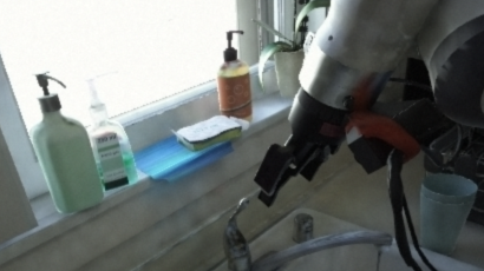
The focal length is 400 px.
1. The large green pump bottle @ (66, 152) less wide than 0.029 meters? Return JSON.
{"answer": false}
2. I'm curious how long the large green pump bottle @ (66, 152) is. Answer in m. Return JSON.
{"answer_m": 0.145}
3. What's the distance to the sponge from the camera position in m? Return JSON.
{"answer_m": 0.740}
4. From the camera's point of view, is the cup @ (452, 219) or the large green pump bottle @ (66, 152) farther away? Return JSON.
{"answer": "cup"}
